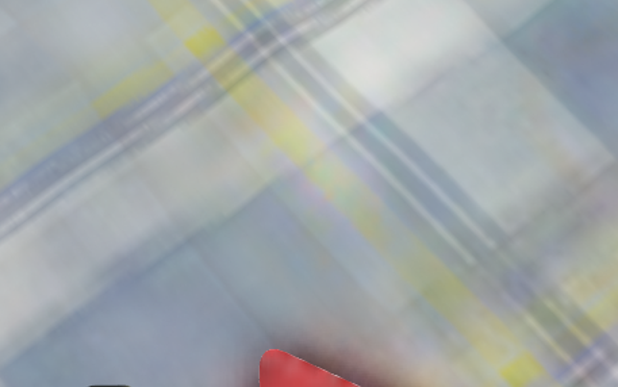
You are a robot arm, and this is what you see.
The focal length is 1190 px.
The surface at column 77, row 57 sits 24.0 cm from the camera.
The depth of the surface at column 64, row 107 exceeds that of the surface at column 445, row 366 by 3.6 cm.
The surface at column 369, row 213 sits 21.4 cm from the camera.
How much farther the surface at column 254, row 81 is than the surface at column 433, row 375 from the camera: 3.1 cm.
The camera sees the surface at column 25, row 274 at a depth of 22.0 cm.
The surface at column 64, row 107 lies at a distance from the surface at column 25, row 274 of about 3.4 cm.
